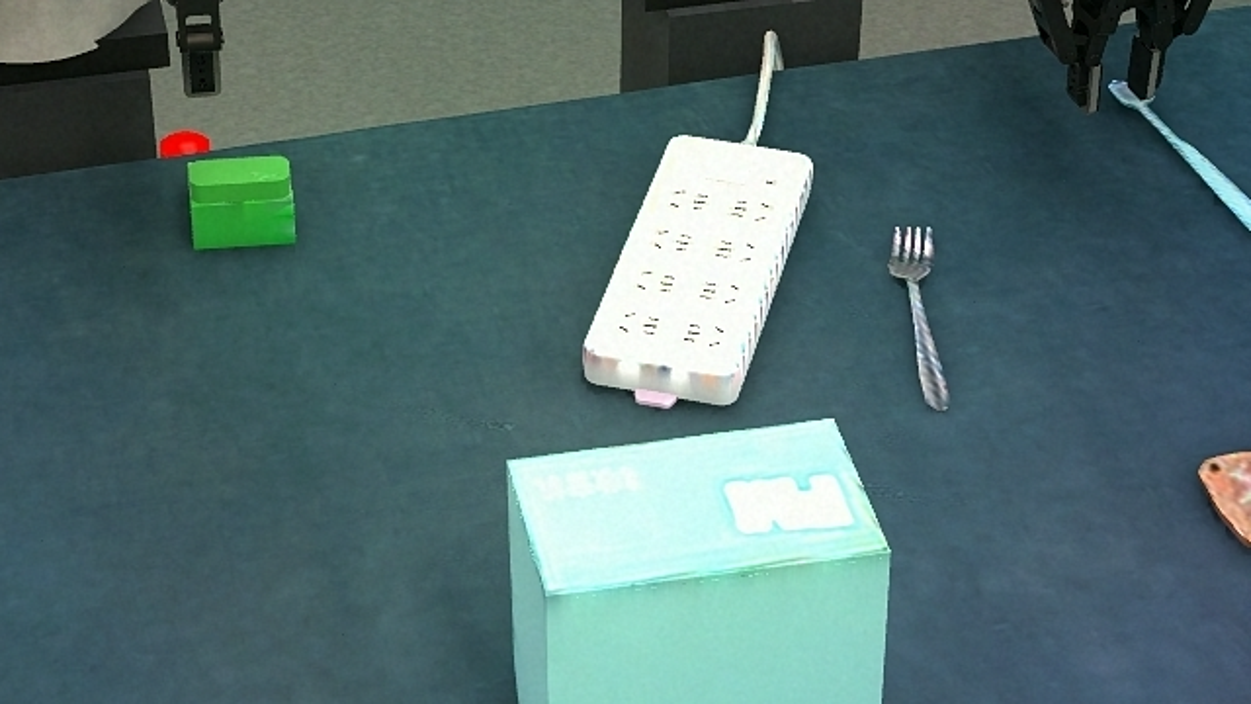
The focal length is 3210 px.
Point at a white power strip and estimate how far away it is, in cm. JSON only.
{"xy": [698, 263], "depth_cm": 195.2}
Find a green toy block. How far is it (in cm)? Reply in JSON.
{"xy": [249, 216], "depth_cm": 198.9}
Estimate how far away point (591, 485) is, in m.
1.57
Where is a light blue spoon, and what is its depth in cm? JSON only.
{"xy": [1230, 196], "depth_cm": 205.4}
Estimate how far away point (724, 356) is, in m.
1.88
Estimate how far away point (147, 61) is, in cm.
215.9
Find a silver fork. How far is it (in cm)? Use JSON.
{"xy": [933, 392], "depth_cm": 189.6}
